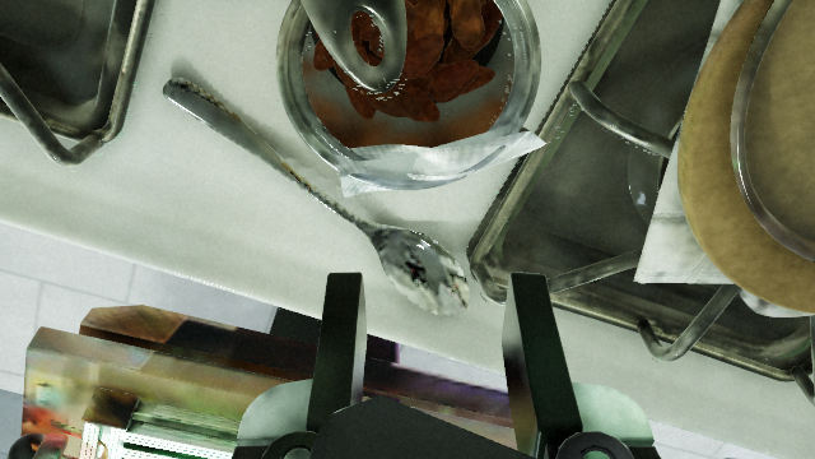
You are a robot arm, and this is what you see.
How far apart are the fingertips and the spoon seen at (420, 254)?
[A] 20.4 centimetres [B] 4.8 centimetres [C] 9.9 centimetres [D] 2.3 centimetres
A
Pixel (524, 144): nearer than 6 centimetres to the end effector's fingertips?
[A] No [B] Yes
A
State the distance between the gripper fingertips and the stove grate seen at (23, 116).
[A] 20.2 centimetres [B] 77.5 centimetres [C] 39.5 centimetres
A
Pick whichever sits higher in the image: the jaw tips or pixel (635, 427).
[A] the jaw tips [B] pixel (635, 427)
A
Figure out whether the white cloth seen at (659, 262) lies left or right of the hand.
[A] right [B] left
A
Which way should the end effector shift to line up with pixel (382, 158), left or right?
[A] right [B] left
B
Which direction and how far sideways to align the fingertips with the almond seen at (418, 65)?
0.2 centimetres to the left
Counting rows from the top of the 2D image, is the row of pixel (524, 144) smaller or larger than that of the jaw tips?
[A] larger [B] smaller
B
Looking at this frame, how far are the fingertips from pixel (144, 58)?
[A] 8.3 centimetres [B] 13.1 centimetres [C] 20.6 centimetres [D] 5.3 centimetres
C
